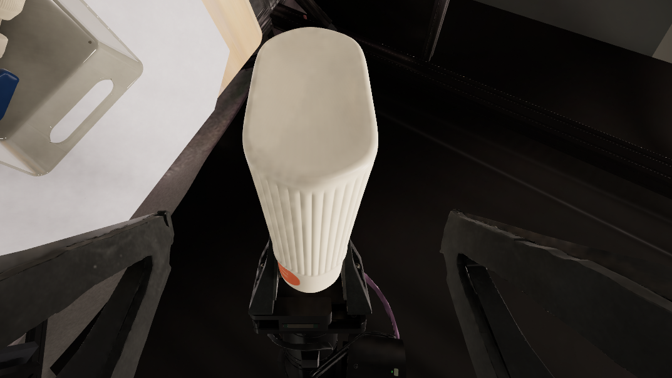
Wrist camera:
### Estimate how far from the lens the cream ribbed bottle at (312,171) is. [cm] Return JSON.
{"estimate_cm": 11}

### what is distance of the surface at (104,4) to the camera
[cm] Return JSON.
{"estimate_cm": 31}

### What's the distance to the surface at (458,118) from the camera position (cm)? Return JSON.
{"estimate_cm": 152}

### What's the range from the camera to the surface at (409,65) (cm)? Return JSON.
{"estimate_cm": 124}

### From this vantage point, how far off is the surface at (480,179) (cm)? Return JSON.
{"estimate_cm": 134}

### Does the surface at (500,13) appear closer to the camera than the surface at (658,335) in this picture? Return JSON.
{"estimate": false}

